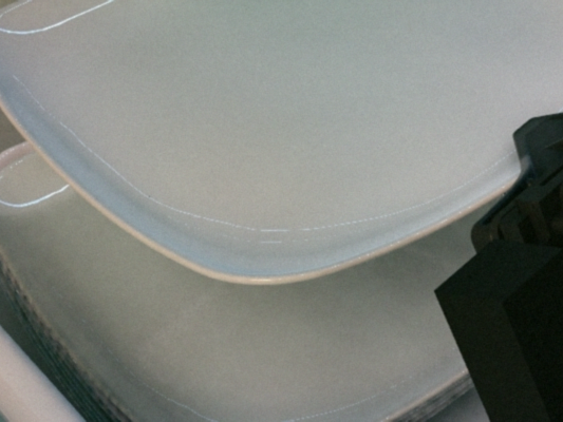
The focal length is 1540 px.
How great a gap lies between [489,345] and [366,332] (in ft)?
0.874

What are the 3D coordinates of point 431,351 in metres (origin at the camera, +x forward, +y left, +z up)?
(0.655, -0.063, -0.060)

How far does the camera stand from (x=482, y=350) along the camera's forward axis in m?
0.406

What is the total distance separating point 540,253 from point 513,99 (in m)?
0.201

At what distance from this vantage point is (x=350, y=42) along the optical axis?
636 millimetres

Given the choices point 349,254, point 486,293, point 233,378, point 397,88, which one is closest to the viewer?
point 486,293

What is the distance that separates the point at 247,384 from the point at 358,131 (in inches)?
5.10

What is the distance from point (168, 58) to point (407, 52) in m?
0.101

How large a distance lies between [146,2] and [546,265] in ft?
1.086

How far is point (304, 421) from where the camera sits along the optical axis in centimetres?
63.5

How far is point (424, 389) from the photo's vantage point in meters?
0.628

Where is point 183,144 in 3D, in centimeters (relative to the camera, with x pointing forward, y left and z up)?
(60.5, 3.9, 2.6)

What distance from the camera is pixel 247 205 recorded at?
57.2 centimetres

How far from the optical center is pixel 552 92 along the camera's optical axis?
0.592 m

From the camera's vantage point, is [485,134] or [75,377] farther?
[75,377]

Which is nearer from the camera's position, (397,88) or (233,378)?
(397,88)

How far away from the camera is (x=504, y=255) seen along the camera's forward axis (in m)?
0.407

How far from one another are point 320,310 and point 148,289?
3.19 inches

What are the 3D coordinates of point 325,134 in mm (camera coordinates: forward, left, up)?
(595, -17, 29)

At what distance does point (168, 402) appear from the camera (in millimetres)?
651

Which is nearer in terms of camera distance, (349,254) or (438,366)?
(349,254)

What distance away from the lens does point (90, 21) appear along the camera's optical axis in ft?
2.203

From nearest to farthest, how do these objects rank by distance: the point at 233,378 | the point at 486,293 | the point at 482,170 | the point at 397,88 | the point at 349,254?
1. the point at 486,293
2. the point at 349,254
3. the point at 482,170
4. the point at 397,88
5. the point at 233,378
